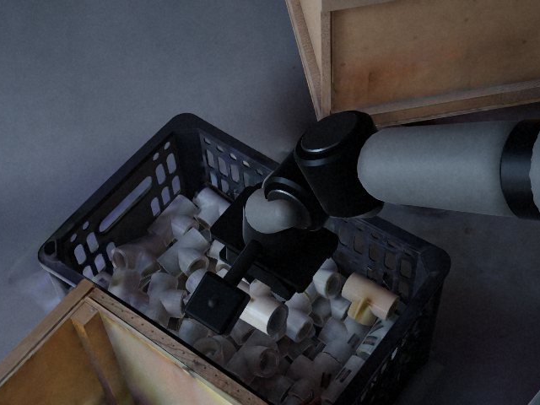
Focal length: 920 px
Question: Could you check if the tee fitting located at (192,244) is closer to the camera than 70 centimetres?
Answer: no

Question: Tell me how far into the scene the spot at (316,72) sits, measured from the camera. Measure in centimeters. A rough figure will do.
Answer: approx. 128 centimetres

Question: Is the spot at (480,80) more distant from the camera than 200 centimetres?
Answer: no

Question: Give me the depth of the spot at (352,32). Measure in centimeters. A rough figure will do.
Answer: approx. 112 centimetres

